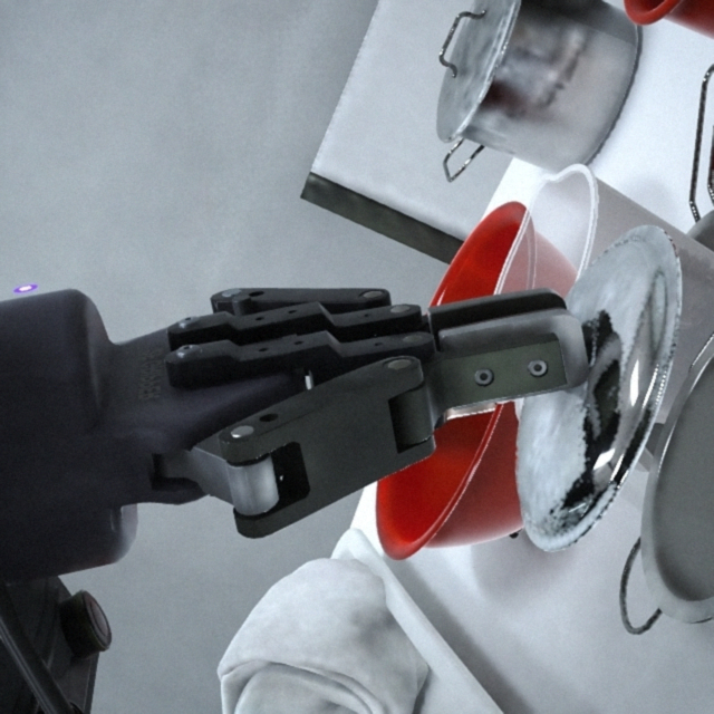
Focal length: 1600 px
Q: Which has the larger distance to the camera, the steel cooking pot near (569, 42) or the domed lid near (632, 329)?
[A] the steel cooking pot [B] the domed lid
A: [A]
Q: Can you tell how far the spot at pixel (230, 668) is from the camera?
[A] 35.6 centimeters [B] 75.5 centimeters [C] 7.9 centimeters [D] 16.8 centimeters
A: [B]
Q: How far does the spot at pixel (403, 112) lie from the point of view of this shot?
[A] 261.3 centimeters [B] 930.5 centimeters [C] 493.1 centimeters [D] 138.5 centimeters
A: [D]
Q: Estimate the real-world distance between the steel cooking pot near (569, 42) and the flat lid near (476, 30).
[A] 10.1 centimeters [B] 19.3 centimeters [C] 36.7 centimeters [D] 5.3 centimeters
A: [D]
